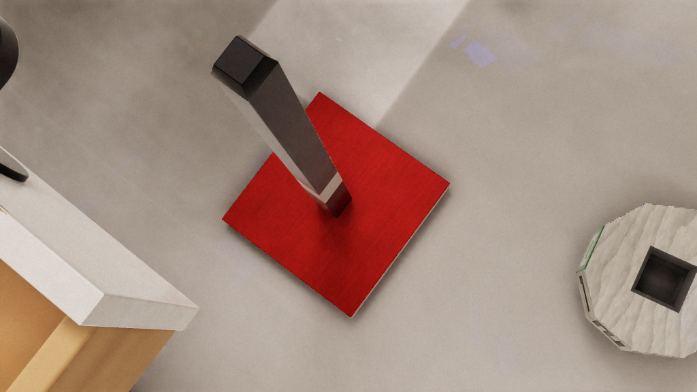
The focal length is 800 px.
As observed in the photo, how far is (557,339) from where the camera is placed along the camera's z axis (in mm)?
356

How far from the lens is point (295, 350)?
366mm

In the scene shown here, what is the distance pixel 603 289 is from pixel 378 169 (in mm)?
112

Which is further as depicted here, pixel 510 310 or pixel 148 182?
pixel 148 182

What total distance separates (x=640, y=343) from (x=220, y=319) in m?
0.184

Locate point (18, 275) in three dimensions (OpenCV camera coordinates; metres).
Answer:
(-0.106, 0.025, 0.256)

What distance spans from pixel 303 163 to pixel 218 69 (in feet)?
0.264

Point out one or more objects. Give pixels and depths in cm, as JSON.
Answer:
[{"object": "red stand", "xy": [332, 215], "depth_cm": 36.4}]

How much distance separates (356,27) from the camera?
15.42 inches

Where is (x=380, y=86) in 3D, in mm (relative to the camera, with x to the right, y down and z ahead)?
(15, -53, 385)

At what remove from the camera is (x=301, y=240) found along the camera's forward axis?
0.367 m

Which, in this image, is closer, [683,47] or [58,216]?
[58,216]

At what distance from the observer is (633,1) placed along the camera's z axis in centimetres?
38.0

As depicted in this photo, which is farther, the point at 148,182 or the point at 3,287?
the point at 148,182

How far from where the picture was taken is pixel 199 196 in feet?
1.261

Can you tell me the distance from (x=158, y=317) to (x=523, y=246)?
19.0cm

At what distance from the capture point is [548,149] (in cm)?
37.1

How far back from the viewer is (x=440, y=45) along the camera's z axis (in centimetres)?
38.6
